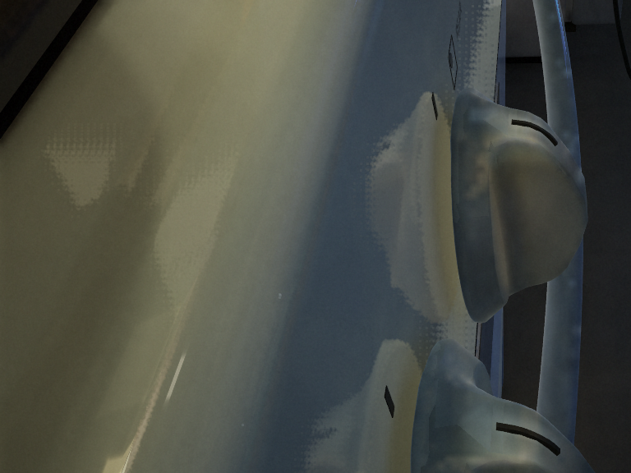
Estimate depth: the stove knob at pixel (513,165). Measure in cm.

17.4

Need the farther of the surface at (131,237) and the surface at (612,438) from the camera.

surface at (612,438)

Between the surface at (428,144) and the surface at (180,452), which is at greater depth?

surface at (428,144)

